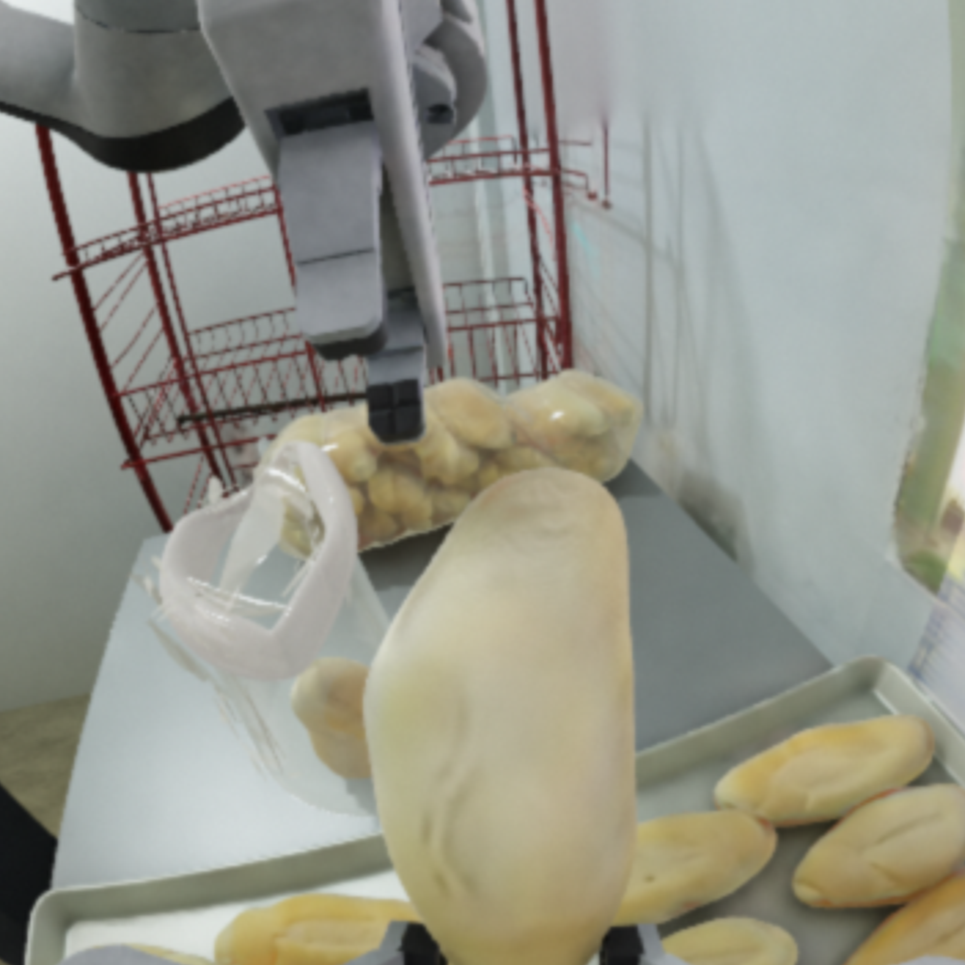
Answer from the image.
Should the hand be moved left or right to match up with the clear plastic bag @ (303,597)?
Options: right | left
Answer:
left
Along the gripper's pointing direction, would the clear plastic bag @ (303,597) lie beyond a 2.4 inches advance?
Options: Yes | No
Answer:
Yes
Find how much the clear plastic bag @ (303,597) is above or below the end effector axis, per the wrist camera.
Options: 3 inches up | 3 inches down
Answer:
3 inches up
